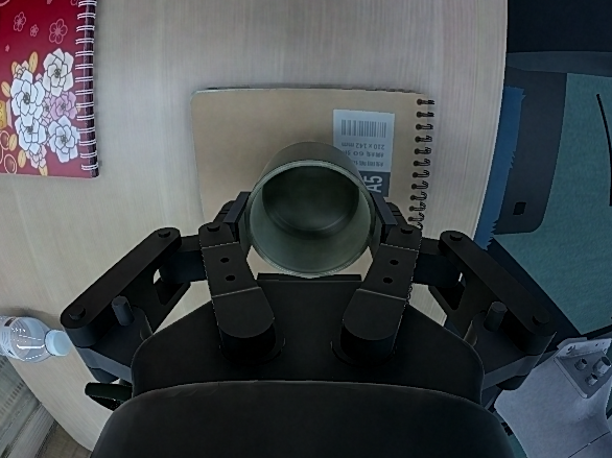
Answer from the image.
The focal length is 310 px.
Report fingertip-to-red calendar at pixel x=37, y=73 range. -> 23.6 cm
